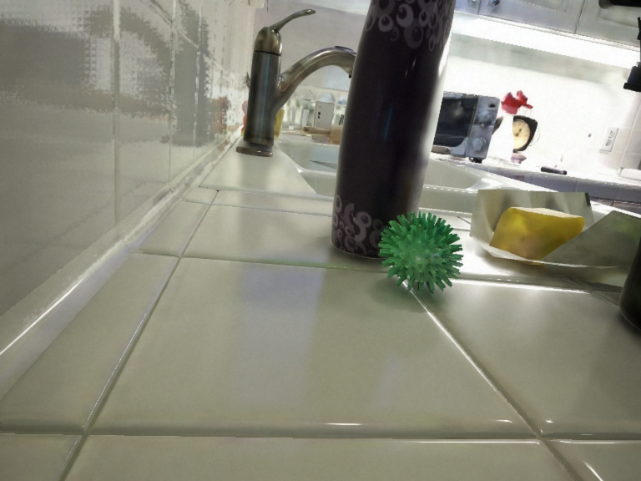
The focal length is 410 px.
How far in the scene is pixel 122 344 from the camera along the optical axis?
4.70 inches

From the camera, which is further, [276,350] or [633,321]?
[633,321]

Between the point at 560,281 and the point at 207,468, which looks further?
the point at 560,281

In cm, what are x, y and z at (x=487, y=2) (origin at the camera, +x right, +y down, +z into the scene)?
(56.8, -81.0, 138.9)

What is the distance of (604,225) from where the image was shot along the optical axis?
0.224 m

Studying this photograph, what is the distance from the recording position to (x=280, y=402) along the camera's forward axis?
0.343 feet

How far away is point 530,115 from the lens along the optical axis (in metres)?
1.782

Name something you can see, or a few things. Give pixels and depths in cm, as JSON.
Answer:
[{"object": "green spiky ball", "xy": [430, 259], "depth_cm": 17.4}, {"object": "tap lever", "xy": [268, 37], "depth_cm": 67.3}]

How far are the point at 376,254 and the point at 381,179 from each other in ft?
0.138

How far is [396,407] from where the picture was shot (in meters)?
0.109

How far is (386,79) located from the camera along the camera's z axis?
0.623 feet

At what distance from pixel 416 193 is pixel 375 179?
44 mm

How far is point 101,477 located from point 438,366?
0.317 ft

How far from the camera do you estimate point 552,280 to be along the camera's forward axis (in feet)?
0.778

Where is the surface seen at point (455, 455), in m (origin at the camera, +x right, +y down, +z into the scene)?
(0.032, 0.050, 0.096)

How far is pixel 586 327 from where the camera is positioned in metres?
0.178

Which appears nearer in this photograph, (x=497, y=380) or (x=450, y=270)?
(x=497, y=380)

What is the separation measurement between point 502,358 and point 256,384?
0.285 feet
